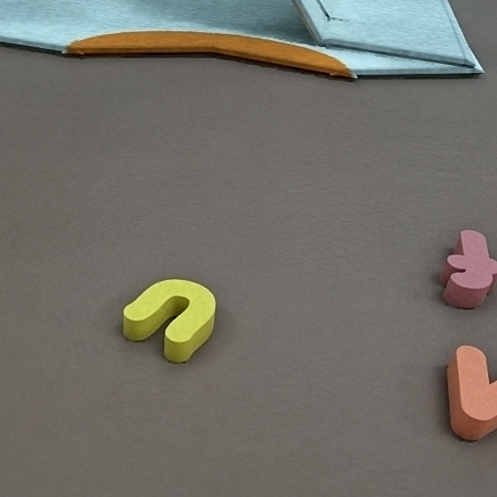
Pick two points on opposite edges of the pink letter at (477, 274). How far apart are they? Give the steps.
Actual size ≈ 1.7 cm
Endpoints: (446, 259), (496, 284)
Size in the image = √((496 − 446)² + (284 − 259)²) = 56 px
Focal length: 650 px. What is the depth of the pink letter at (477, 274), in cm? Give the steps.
Depth = focal length × actual size / size in the image = 650 × 1.7 / 56 = 19.7 cm
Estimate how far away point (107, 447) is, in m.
0.16
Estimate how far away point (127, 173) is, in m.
0.26
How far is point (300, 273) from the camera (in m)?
0.21
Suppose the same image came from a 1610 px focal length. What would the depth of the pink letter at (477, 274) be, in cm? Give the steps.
Depth = focal length × actual size / size in the image = 1610 × 1.7 / 56 = 48.9 cm
